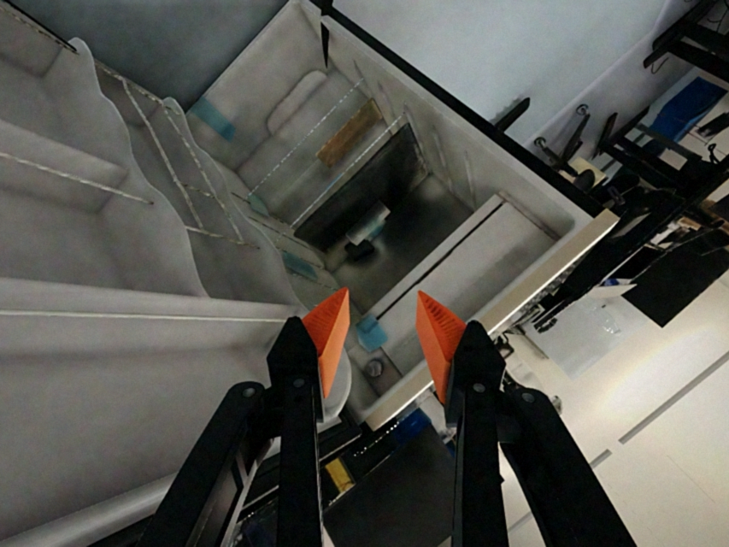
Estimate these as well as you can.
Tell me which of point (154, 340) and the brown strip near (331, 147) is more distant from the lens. the brown strip near (331, 147)
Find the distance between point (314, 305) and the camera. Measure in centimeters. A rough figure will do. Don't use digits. sixty-five centimetres
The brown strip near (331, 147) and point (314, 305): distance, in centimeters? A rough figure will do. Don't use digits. forty-one centimetres
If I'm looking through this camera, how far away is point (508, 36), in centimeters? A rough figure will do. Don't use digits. one hundred twenty-seven centimetres
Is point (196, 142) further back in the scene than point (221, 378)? yep
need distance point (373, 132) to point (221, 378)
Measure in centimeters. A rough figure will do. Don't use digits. seventy-six centimetres
